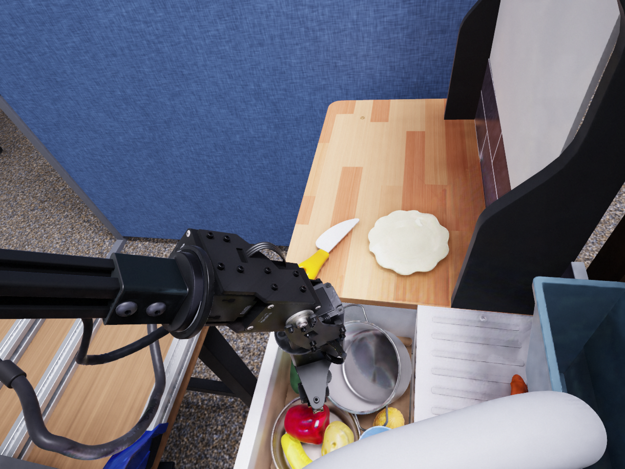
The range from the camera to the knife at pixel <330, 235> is forty-nine centimetres.
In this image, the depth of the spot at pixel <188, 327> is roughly nineteen centimetres.
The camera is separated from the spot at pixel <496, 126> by forty-six centimetres.
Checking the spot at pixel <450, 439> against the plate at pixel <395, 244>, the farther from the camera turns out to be the plate at pixel <395, 244>.
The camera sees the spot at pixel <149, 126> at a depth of eighty-seven centimetres.
